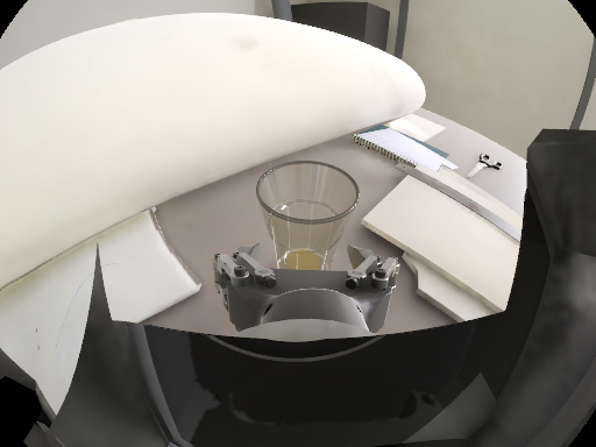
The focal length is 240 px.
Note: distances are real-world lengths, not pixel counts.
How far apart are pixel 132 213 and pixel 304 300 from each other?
1.044 feet

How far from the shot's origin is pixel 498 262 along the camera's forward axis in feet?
0.859

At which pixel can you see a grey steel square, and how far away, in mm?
(503, 226), 311 mm

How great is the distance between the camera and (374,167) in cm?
46.5

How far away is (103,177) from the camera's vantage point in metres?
0.207

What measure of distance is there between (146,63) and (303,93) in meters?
0.235

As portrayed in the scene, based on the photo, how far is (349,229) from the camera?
1.099ft

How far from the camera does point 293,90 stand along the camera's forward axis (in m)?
0.328

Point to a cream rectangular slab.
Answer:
(398, 214)

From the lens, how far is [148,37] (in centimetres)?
18.8

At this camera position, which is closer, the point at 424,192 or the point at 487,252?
the point at 487,252

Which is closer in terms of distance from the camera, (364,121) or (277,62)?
(277,62)

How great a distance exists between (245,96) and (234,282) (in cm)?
25.9

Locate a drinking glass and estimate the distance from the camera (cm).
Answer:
[312,197], 25.2 cm

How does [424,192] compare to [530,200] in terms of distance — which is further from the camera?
[424,192]

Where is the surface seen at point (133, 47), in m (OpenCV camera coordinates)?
(-0.188, -0.202, 0.178)

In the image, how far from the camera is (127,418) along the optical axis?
0.011 metres

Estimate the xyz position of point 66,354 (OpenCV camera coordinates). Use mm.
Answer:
(-271, 153, 159)

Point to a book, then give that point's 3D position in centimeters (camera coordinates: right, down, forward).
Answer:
[370, 146], at (16.3, -17.3, 50.6)

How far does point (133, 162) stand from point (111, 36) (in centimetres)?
16.9

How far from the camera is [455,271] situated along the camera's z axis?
25.4cm

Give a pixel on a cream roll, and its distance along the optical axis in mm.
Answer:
(227, 115), 282 mm
